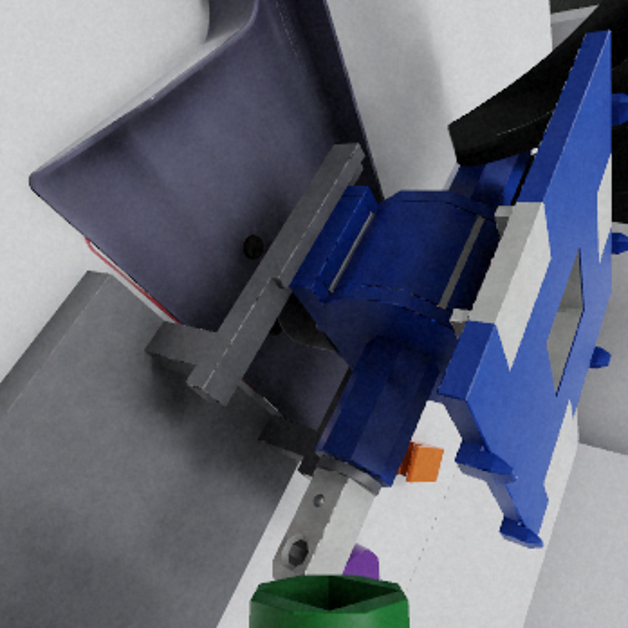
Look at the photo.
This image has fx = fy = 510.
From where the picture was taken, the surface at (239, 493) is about twenty-one centimetres away.
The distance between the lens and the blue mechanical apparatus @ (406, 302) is fourteen centimetres.
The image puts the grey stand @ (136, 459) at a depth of seventeen centimetres.
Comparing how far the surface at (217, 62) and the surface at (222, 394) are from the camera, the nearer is the surface at (222, 394).
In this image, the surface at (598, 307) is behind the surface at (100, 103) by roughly three centimetres.
